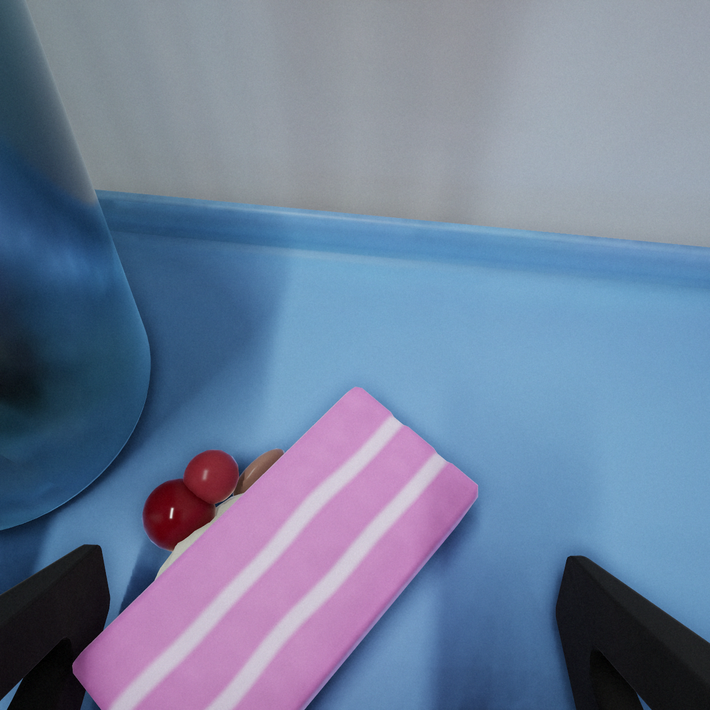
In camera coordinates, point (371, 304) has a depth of 0.152 m.
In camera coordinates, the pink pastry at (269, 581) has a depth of 0.096 m.
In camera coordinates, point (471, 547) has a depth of 0.125 m.
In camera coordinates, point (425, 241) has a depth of 0.155 m.
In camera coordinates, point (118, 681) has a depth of 0.089 m.
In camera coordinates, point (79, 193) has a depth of 0.089 m.
